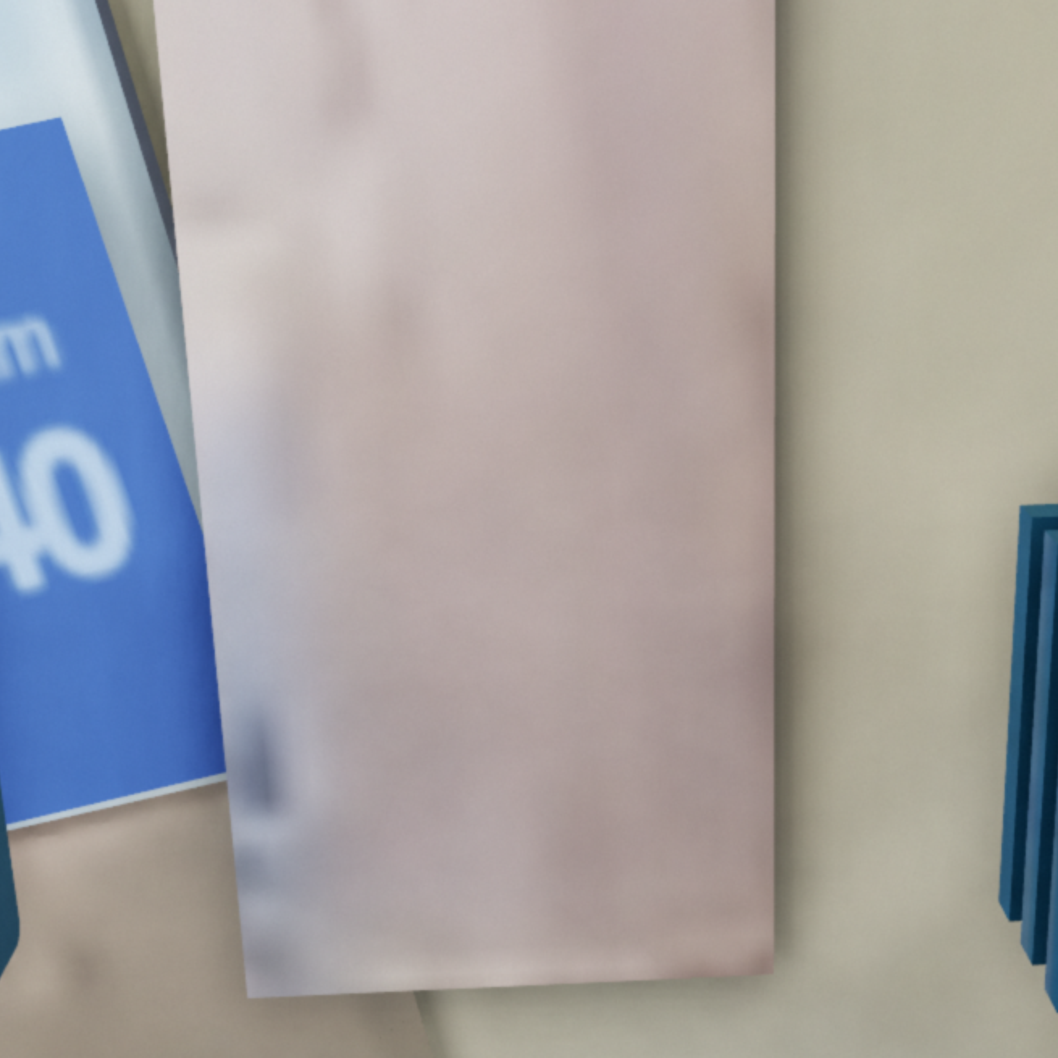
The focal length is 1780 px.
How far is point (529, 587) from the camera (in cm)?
10.2
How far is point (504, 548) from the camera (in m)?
0.101
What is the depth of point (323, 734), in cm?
10.4
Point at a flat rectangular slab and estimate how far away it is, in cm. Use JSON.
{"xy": [406, 708], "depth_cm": 10.4}
